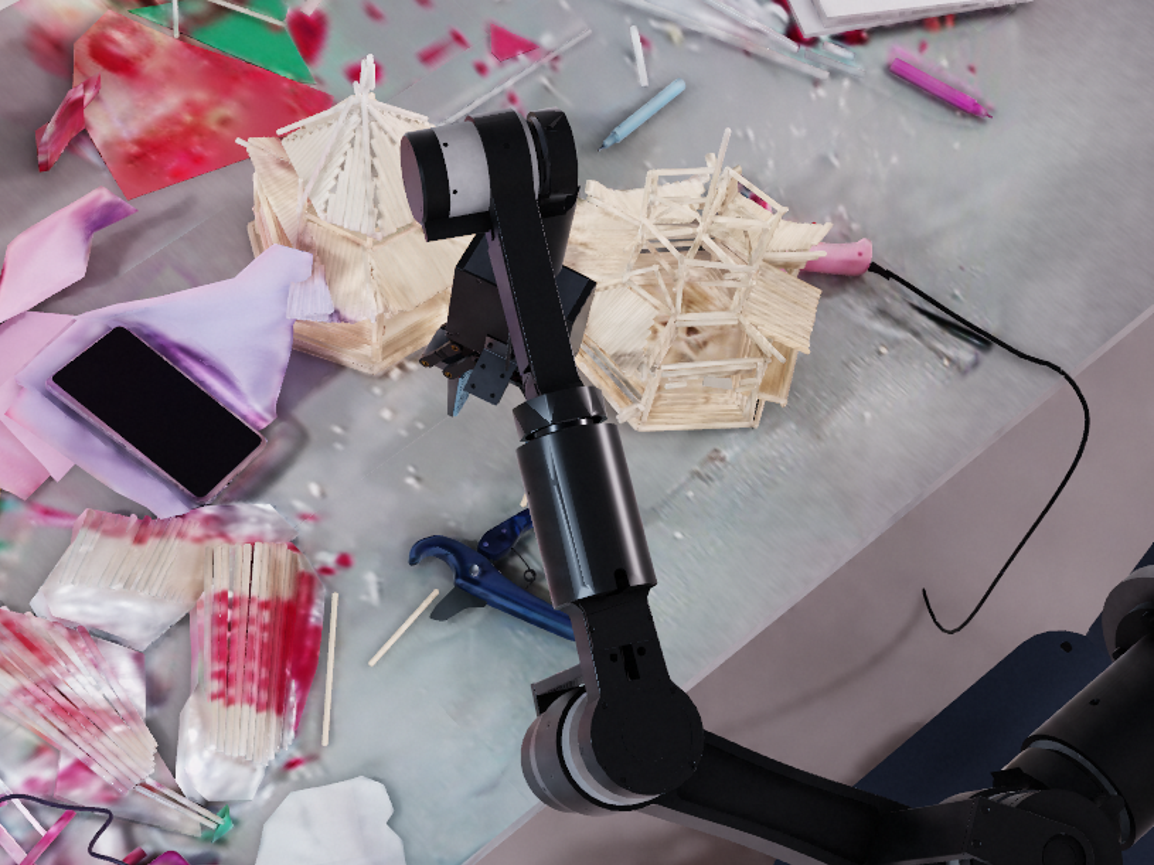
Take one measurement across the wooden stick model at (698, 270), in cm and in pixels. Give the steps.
Real size ~ 22.2 cm
Edge pixels: (696, 168), (702, 428)
Size in pixels = sqrt((702 - 696)**2 + (428 - 168)**2) = 260 px
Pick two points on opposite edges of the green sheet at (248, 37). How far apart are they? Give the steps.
Real size ~ 13.1 cm
Edge pixels: (177, 9), (302, 59)
Size in pixels = sqrt((302 - 177)**2 + (59 - 9)**2) = 135 px
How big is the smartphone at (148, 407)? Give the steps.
Real size ~ 16.6 cm
Edge pixels: (80, 353), (234, 476)
Size in pixels = sqrt((234 - 80)**2 + (476 - 353)**2) = 197 px
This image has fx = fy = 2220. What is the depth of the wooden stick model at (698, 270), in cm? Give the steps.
Depth = focal length * real size / size in pixels = 2220 * 22.2 / 260 = 189.6 cm
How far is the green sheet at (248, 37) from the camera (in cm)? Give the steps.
Depth = focal length * real size / size in pixels = 2220 * 13.1 / 135 = 215.4 cm
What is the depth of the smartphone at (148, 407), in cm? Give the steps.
Depth = focal length * real size / size in pixels = 2220 * 16.6 / 197 = 187.1 cm
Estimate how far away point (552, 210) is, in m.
1.452
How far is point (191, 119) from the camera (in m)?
2.027
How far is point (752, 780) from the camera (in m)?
1.430
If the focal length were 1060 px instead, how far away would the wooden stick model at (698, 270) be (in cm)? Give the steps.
Depth = focal length * real size / size in pixels = 1060 * 22.2 / 260 = 90.5 cm
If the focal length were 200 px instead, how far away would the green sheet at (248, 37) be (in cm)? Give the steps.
Depth = focal length * real size / size in pixels = 200 * 13.1 / 135 = 19.4 cm
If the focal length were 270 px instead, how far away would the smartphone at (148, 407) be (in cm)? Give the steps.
Depth = focal length * real size / size in pixels = 270 * 16.6 / 197 = 22.8 cm
